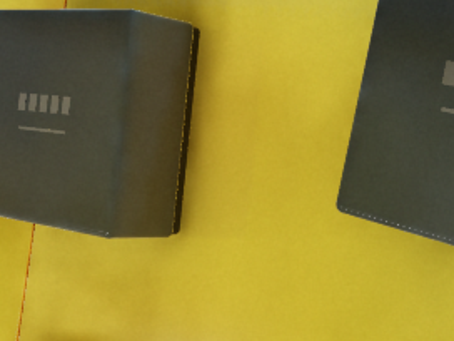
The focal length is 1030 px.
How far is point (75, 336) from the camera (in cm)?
58.3
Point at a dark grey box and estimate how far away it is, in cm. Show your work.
Location: (95, 142)
Endpoints: (72, 232), (95, 8)
Span in pixels = √((95 − 72)² + (232 − 8)²) = 225 px
Actual span ≈ 11.2 cm
Distance = focal length × actual span ÷ span in pixels = 1030 × 11.2 ÷ 225 = 51.3 cm
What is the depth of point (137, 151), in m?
0.505
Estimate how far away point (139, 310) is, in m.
0.553
